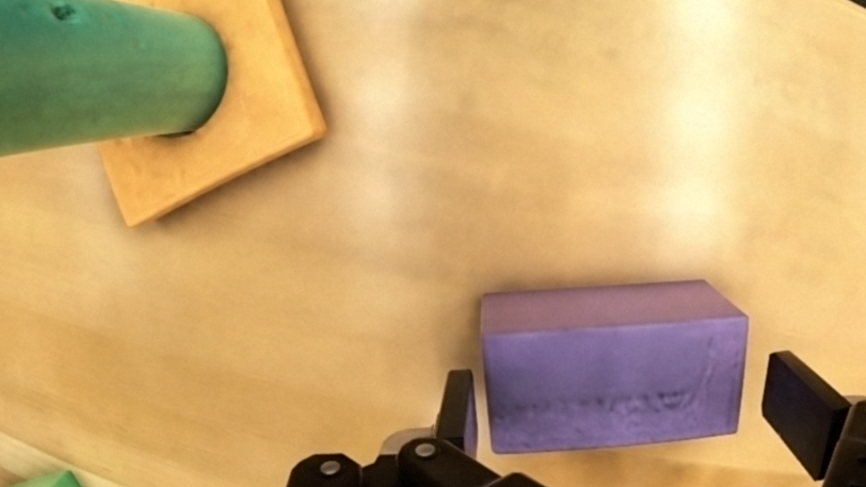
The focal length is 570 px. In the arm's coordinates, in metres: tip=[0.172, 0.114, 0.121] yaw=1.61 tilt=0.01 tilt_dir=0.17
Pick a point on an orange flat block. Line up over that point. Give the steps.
Orange flat block: at (255, 20)
Spot straight below the gripper: (604, 340)
Offset right in the picture ≈ -0.103 m
Offset up in the picture ≈ 0.110 m
Picture right, in the arm's axes = (cos(yaw), sin(yaw)) = (cos(1.61), sin(1.61)) = (-0.039, 0.999)
Picture up, in the arm's axes = (-sin(yaw), cos(yaw)) = (-0.999, -0.039)
Move = offset right × picture right + offset up × picture up = -0.103 × (-0.039, 0.999) + 0.110 × (-0.999, -0.039) = (-0.106, -0.107) m
New position = tip + move = (0.172, 0.114) + (-0.106, -0.107) = (0.066, 0.007) m
Length of the move = √((-0.106)² + (-0.107)²) = 0.151 m
Lined up to begin with (within 0.02 m)? 0.151 ≥ 0.02, so no
